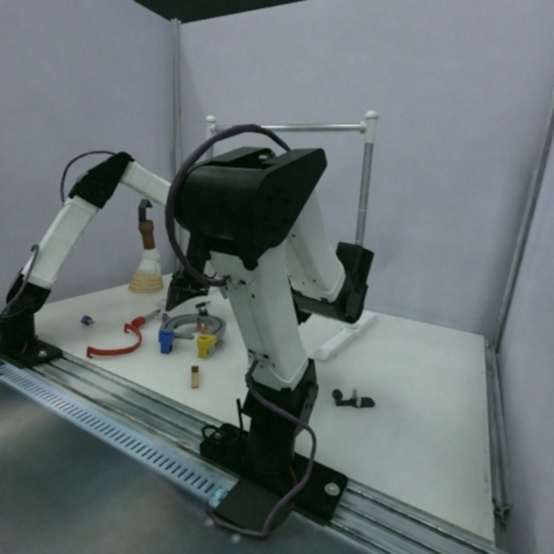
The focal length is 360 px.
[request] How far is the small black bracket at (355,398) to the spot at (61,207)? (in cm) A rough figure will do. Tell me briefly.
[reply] I'd say 100 cm.
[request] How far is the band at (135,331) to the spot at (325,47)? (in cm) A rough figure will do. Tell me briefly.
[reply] I'd say 99 cm.
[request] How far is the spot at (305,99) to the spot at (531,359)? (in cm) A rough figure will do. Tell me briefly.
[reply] I'd say 97 cm.
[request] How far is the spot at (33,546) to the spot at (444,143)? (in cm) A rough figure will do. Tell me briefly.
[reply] I'd say 114 cm.
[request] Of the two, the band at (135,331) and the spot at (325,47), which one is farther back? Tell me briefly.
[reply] The spot at (325,47).
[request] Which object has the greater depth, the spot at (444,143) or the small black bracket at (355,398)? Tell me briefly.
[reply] My answer is the spot at (444,143).
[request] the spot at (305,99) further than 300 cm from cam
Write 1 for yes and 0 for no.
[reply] 0
